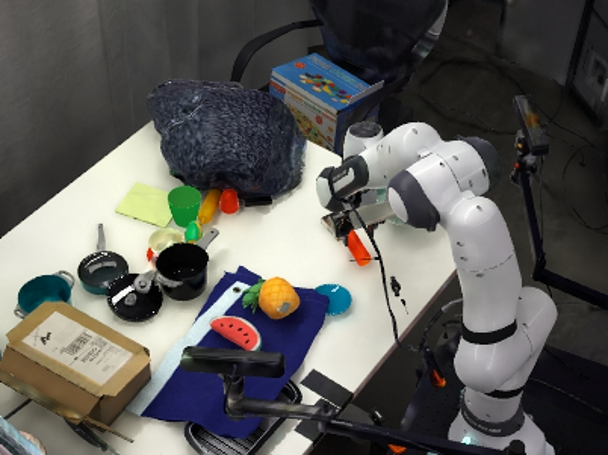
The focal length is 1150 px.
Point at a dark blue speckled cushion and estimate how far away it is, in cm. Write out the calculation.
Position in the image: (259, 136)
Edge pixels: (161, 137), (306, 144)
Size in pixels = √((306 - 161)² + (144 - 137)²) = 145 px
Real size ≈ 37.1 cm
Depth = focal length · real size / size in pixels = 1150 · 37.1 / 145 = 294.2 cm
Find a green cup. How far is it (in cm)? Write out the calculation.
Position in the image: (182, 203)
Edge pixels: (169, 207), (199, 207)
Size in pixels = 199 - 169 = 30 px
Real size ≈ 6.9 cm
Depth = focal length · real size / size in pixels = 1150 · 6.9 / 30 = 264.5 cm
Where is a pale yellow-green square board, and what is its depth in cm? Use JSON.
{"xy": [141, 198], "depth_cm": 279.7}
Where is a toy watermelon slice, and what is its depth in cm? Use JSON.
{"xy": [224, 324], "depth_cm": 248.7}
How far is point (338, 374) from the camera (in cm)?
248.5
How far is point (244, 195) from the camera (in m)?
2.795
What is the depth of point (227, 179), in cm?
276.5
